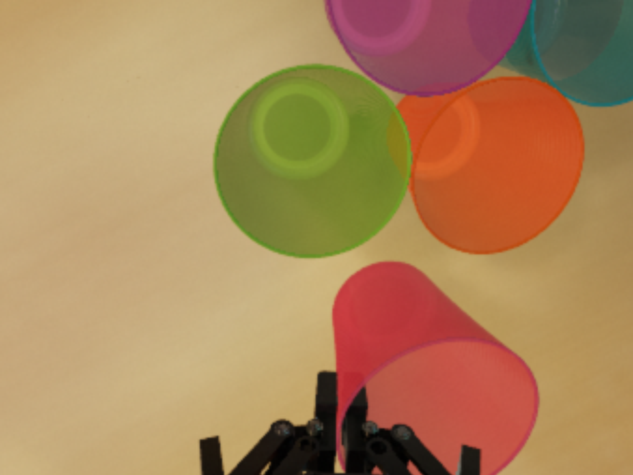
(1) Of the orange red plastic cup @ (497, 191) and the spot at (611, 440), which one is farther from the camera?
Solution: the spot at (611, 440)
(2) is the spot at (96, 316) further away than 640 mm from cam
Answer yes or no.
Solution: no
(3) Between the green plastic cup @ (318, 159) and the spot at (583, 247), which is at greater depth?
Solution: the spot at (583, 247)
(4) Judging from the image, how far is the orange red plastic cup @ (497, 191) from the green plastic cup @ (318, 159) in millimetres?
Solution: 96 mm
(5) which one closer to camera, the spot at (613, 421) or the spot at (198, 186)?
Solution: the spot at (198, 186)
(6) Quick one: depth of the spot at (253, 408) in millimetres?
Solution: 317 mm
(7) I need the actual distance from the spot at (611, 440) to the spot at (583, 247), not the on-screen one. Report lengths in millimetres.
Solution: 199 mm
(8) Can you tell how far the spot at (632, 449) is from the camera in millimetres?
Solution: 392 mm
